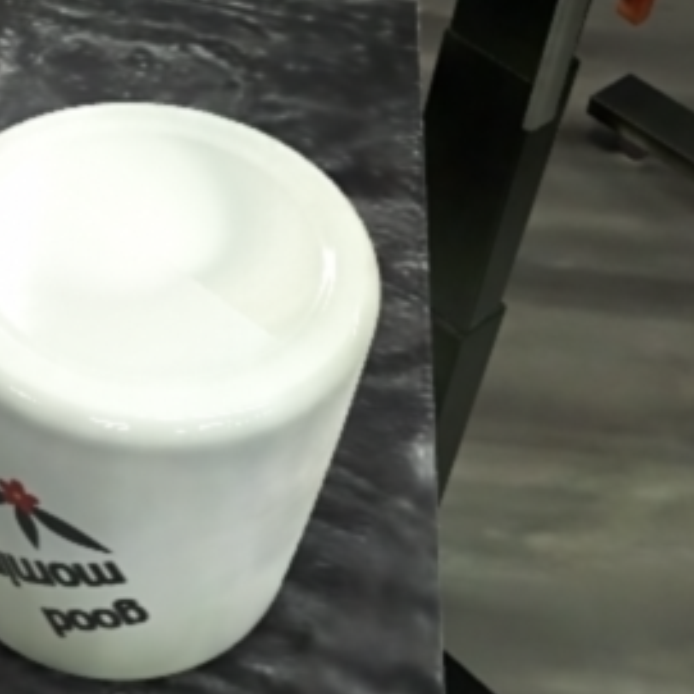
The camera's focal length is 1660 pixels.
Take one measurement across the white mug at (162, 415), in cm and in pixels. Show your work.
Real size: about 13.0 cm
Edge pixels: (63, 110), (236, 642)
Size in pixels = sqrt((236 - 63)^2 + (642 - 110)^2) = 559 px
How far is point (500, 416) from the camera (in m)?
1.749
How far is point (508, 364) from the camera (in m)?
1.799
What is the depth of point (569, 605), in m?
1.595
